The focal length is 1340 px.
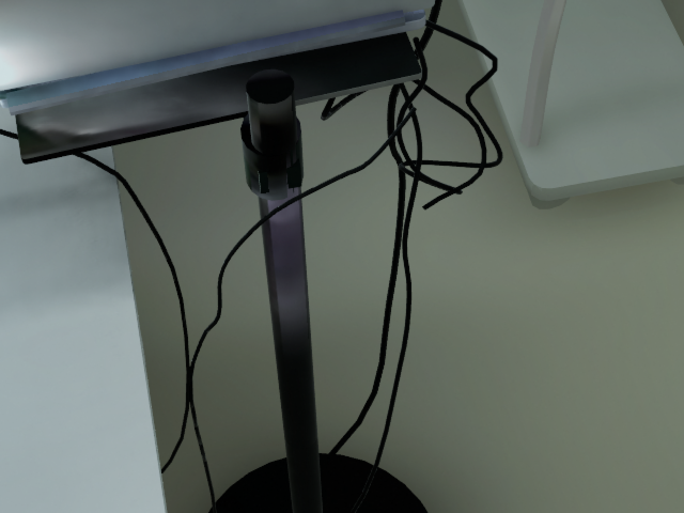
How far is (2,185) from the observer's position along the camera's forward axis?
1227 millimetres

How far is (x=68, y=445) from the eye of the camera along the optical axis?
1.07 m

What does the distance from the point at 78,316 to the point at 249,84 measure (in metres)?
0.27

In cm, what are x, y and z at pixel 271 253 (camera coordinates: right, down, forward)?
(-6.1, -0.2, 116.7)

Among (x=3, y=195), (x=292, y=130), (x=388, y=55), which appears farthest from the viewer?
(x=3, y=195)

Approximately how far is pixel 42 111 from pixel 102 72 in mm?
60

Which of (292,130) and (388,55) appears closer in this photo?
(292,130)

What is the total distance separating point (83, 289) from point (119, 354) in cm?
7.5

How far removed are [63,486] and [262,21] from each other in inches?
15.71

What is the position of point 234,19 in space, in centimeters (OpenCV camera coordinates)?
(-8.5, -18.7, 106.2)

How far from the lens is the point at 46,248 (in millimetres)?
1185

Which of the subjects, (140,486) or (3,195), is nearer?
(140,486)

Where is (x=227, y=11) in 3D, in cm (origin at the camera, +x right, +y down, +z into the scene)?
(-9.0, -19.1, 104.9)

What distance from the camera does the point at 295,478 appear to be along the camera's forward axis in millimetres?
1523

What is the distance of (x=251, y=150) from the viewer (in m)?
1.06

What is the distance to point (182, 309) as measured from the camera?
55.40 inches

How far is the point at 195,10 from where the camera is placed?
1038mm

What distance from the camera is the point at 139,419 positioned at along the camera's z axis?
1.09 m

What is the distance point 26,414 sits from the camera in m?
1.09

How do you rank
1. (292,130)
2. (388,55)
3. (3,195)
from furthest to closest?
(3,195)
(388,55)
(292,130)

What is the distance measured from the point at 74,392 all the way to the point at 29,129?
8.53 inches

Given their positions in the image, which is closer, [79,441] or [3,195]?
[79,441]

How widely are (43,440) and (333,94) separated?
1.192 ft
